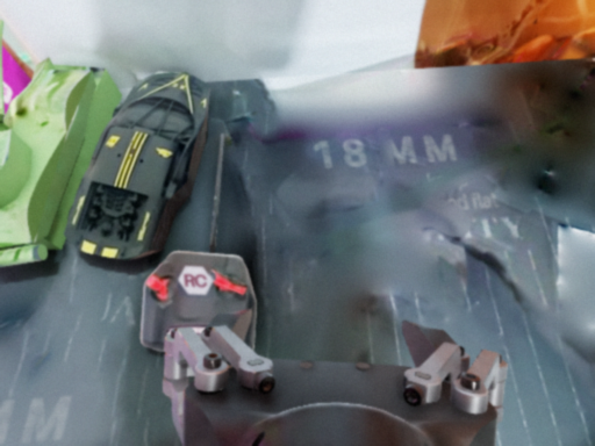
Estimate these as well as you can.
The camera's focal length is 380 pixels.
Estimate depth: the point at (385, 369). (Unit: centimeters) Digits only.
=> 13.3
How far off is the point at (20, 100) from whoever took this picture, in centimeters? Digits only.
=> 32.4
please estimate depth for the point at (123, 185)
(Unit: centimeters) Digits only.
=> 29.9
